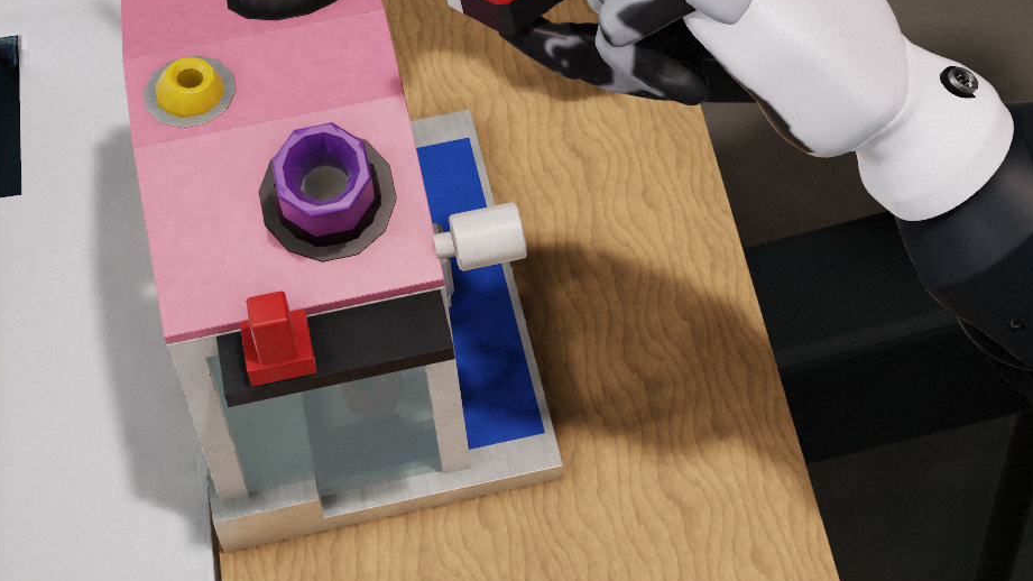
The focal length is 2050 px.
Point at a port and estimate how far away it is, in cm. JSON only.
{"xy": [329, 173], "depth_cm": 77.0}
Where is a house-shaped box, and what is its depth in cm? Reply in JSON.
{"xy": [358, 415], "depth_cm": 81.8}
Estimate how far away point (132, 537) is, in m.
0.86
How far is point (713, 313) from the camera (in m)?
0.92
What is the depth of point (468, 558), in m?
0.85
